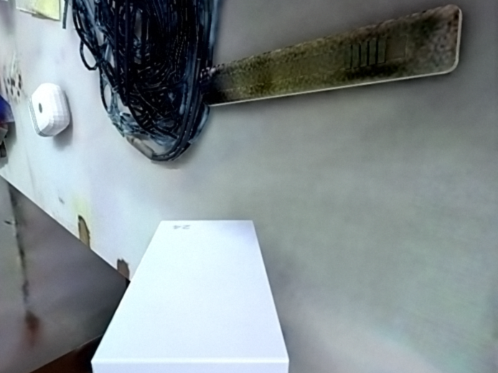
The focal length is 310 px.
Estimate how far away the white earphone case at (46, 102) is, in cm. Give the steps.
True size ~ 5.3 cm
Edges: (42, 83), (55, 135)
Apparent size = sqrt((55 - 42)**2 + (135 - 83)**2) = 54 px
Distance from the camera = focal length * true size / apparent size = 310 * 5.3 / 54 = 30.4 cm
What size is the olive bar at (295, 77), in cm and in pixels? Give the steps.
True size ~ 11.4 cm
Edges: (203, 102), (460, 35)
Apparent size = sqrt((460 - 203)**2 + (102 - 35)**2) = 266 px
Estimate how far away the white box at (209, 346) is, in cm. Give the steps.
True size ~ 4.5 cm
Edges: (98, 346), (285, 346)
Apparent size = 285 - 98 = 187 px
Distance from the camera = focal length * true size / apparent size = 310 * 4.5 / 187 = 7.5 cm
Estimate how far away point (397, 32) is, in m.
0.108
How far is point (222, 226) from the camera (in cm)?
14.7
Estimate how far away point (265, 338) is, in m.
0.077
